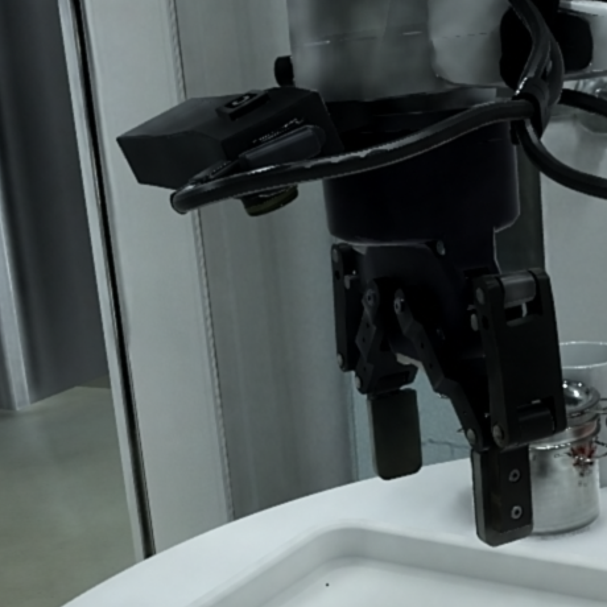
- camera-to-point at x=378, y=17 distance: 15.8 in
- lens-to-point at x=438, y=124 distance: 12.3 in
- distance camera to the point at x=451, y=201: 16.4 in
- camera-to-point at x=316, y=96 distance: 13.9 in
- farther from camera (the point at x=430, y=285 vs the point at x=184, y=275): the point at x=184, y=275
